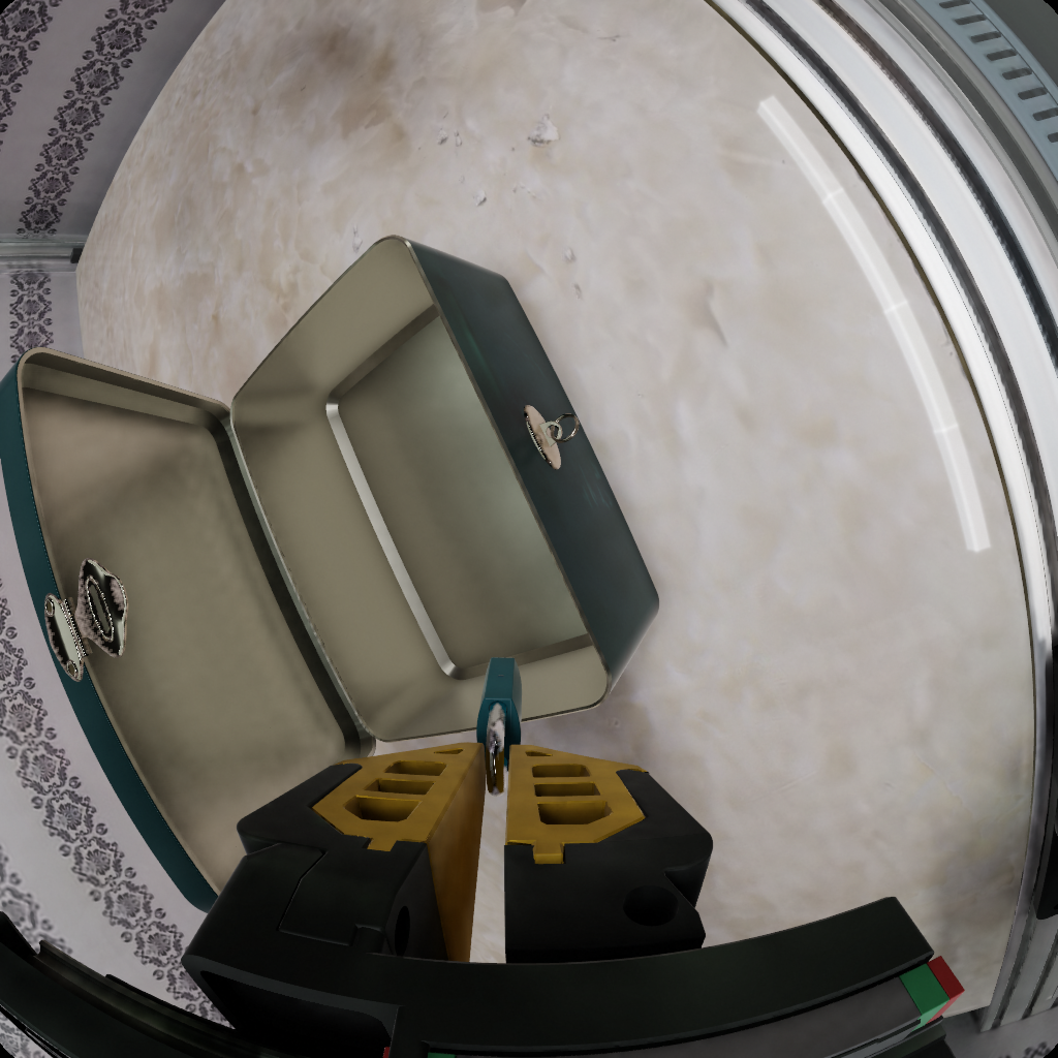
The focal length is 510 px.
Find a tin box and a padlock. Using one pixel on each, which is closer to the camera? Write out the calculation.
Tin box: at (469, 473), depth ≈ 23.0 cm
Padlock: at (497, 696), depth ≈ 12.0 cm
Depths: 12.0 < 23.0
Closer: padlock
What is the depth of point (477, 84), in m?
0.182
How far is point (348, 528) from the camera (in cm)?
24.4
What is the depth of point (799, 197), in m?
0.143
